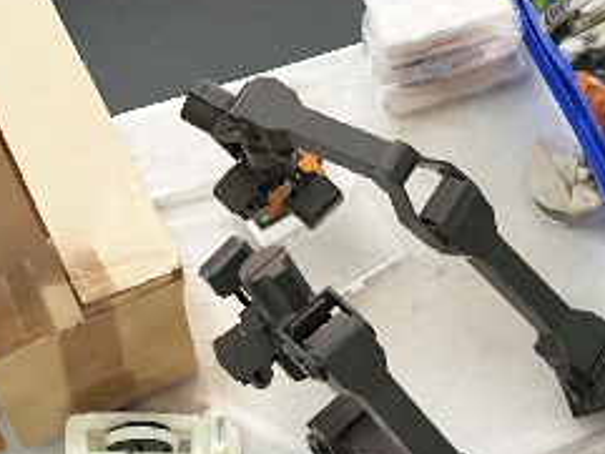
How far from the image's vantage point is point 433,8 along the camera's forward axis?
2399mm

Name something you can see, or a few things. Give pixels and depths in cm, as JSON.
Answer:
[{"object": "wrapped pack", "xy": [425, 23], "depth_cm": 239.0}, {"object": "large brown cardboard box", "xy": [46, 277], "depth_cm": 209.7}]

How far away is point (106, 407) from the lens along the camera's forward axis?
2.334 m

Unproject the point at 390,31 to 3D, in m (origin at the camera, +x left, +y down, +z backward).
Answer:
(-0.112, -0.250, -2.393)

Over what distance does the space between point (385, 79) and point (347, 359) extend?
0.613 m

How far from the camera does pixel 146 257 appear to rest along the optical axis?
2.092 m

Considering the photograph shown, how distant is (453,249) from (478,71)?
0.451 m

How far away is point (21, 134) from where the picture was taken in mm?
2152

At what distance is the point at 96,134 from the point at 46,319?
23.1 cm

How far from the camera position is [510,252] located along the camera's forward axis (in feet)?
7.051

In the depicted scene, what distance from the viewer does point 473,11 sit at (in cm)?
238.9

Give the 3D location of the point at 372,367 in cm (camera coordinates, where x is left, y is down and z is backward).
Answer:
(-7.3, 14.6, -194.6)

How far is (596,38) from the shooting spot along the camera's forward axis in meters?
2.477

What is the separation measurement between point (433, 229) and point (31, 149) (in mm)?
464

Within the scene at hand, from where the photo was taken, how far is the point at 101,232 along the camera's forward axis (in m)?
2.102
